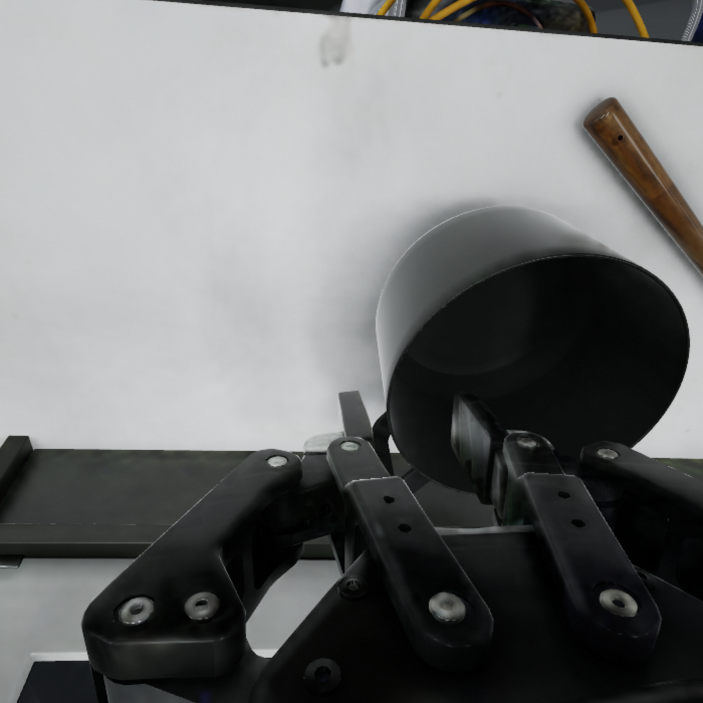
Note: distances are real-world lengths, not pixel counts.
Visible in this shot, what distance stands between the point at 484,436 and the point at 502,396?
0.541 ft

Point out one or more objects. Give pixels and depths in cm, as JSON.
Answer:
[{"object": "wooden spoon", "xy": [628, 162], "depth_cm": 23.8}]

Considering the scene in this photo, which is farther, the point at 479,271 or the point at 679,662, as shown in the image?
the point at 479,271

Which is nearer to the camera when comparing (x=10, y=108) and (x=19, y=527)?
(x=10, y=108)

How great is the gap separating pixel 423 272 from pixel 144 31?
150 millimetres

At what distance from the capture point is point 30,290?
26.0 cm

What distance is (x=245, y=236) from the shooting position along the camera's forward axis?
0.254 m

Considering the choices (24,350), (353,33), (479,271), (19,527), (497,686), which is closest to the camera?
(497,686)

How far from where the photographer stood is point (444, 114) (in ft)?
0.756

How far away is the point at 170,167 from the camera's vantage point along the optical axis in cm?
23.2

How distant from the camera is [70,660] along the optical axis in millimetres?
221

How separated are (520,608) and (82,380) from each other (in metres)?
0.283

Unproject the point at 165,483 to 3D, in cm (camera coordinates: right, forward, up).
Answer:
(-11.4, 30.4, -8.1)

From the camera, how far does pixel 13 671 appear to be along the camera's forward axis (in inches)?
8.26

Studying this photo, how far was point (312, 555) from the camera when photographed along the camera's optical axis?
274 millimetres

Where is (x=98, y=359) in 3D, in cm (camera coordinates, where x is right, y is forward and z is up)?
(-14.6, 28.5, -0.4)

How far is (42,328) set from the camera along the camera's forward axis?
0.893 ft
